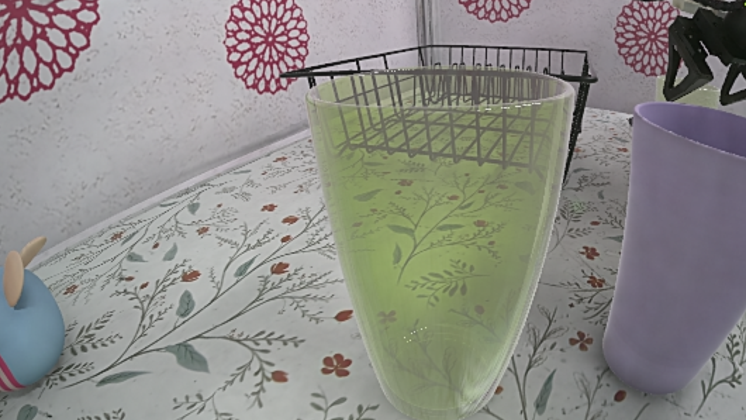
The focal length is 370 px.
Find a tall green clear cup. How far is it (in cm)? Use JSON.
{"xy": [480, 200], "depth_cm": 8.5}
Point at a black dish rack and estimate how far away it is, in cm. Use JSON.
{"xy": [577, 124], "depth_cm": 31.3}
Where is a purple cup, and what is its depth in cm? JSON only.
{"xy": [697, 203], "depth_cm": 9.5}
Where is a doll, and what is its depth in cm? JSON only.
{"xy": [26, 343], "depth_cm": 12.7}
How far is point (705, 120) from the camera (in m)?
0.140
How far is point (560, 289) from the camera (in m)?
0.222
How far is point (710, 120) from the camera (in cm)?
13.8
